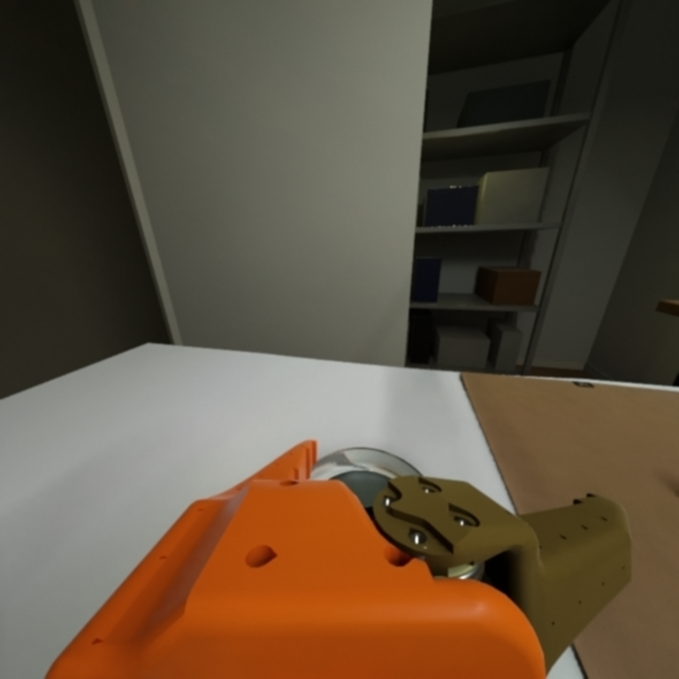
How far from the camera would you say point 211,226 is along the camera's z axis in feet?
2.307

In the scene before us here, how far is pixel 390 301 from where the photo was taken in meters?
0.700

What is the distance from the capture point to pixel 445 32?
3.716 ft

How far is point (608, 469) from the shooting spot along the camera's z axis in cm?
14.9

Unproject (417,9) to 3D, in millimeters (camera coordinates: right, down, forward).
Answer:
(154, -651, 491)

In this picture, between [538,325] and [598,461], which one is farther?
[538,325]

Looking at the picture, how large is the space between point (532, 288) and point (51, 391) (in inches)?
70.05

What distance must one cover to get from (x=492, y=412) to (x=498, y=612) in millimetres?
200

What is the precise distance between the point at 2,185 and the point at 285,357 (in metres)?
1.735

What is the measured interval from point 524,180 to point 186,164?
4.742 ft

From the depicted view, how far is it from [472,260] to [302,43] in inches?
60.64

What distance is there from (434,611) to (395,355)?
74.3 cm

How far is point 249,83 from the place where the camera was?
57.4 centimetres

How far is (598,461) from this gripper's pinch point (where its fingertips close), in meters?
0.162

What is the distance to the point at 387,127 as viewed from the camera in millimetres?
564

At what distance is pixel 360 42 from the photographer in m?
0.521

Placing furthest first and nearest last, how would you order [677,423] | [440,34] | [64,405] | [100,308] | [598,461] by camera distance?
[100,308]
[440,34]
[64,405]
[677,423]
[598,461]

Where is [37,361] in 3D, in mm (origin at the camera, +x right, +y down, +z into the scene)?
(-1481, 106, 1221)

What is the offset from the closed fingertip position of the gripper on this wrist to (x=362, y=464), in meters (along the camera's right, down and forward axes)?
(0.012, 0.023, 0.025)

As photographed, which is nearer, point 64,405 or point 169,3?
point 64,405

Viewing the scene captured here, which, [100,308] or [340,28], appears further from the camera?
[100,308]

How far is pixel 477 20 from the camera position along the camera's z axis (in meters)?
1.078

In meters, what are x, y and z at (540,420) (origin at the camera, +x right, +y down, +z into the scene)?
(0.154, 0.062, 0.191)

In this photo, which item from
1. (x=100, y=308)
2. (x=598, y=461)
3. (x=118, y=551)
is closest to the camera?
(x=118, y=551)

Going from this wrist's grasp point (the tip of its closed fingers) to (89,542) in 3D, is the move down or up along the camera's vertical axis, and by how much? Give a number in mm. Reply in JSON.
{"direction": "down", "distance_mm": 43}

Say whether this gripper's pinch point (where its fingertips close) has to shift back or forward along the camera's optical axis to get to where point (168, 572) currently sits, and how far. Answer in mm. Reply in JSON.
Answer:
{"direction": "back", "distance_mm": 88}

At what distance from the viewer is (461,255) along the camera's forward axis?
171.4cm
